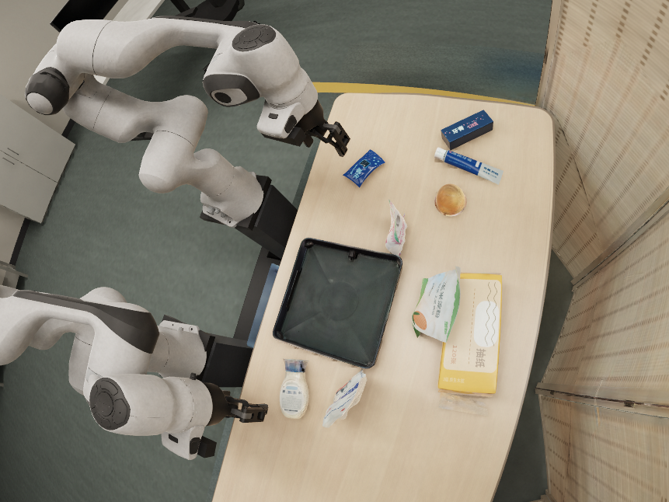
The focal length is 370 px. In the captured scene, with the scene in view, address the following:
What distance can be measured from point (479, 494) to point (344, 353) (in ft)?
1.562

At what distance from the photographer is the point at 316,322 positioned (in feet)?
3.018

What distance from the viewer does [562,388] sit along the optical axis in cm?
96.5

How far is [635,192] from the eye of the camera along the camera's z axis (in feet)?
2.394

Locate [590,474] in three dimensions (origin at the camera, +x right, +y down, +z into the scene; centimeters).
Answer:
(69.1, 59.4, 69.6)

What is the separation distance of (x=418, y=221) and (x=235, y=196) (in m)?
0.497

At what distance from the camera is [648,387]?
0.463 m

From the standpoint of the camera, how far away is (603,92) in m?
0.655

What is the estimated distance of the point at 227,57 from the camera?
0.530 m

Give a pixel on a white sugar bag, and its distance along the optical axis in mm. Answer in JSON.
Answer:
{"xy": [348, 399], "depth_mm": 709}

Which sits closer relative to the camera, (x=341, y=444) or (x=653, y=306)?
(x=653, y=306)

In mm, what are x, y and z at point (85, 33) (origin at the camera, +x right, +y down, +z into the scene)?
(-440, -390, 472)

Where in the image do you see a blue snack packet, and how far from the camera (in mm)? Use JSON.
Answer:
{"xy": [367, 168], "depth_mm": 998}

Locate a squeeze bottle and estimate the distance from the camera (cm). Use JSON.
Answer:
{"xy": [290, 390], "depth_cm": 84.4}

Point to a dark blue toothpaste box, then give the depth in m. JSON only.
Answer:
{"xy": [479, 127], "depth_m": 0.904}

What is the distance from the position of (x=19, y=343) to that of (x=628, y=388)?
1085mm

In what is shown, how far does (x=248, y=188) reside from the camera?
1.024m

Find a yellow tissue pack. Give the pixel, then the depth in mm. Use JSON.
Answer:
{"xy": [478, 329], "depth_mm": 723}

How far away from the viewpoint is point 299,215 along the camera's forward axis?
104.1 cm

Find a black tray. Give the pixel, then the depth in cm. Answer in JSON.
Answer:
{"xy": [336, 305], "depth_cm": 91.9}

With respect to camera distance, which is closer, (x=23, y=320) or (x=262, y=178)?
(x=23, y=320)

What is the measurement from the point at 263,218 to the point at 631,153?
103.7cm

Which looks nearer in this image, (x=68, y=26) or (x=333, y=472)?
(x=68, y=26)
